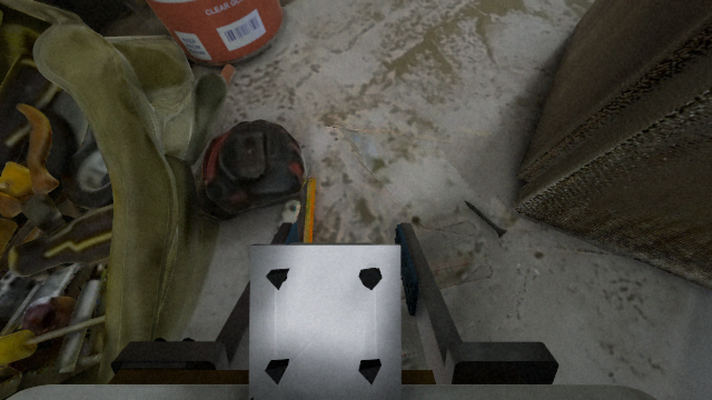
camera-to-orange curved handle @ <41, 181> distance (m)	0.186
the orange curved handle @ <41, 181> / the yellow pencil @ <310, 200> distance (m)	0.170
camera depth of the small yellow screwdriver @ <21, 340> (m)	0.172
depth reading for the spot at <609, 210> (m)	0.177
